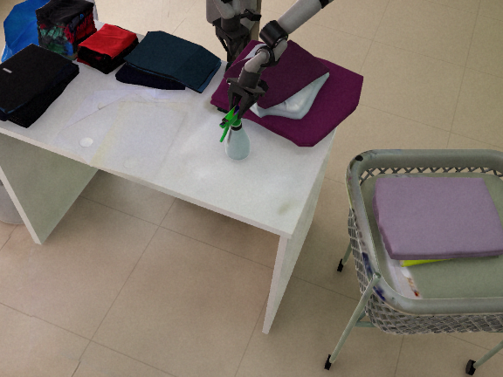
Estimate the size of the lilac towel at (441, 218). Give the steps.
Actual size ≈ 40.1 cm
Edges: (375, 218), (499, 218)
Size in pixels = 499 − 375 = 124 px
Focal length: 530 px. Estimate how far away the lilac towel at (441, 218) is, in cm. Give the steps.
Depth = focal length × actual size ÷ size in pixels = 530 × 40.1 ÷ 124 = 171.4 cm
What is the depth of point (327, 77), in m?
1.83
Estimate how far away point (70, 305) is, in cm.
223.6
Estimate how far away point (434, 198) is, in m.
1.71
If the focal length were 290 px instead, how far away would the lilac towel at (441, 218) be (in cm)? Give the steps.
Depth = focal length × actual size ÷ size in pixels = 290 × 40.1 ÷ 124 = 93.8 cm
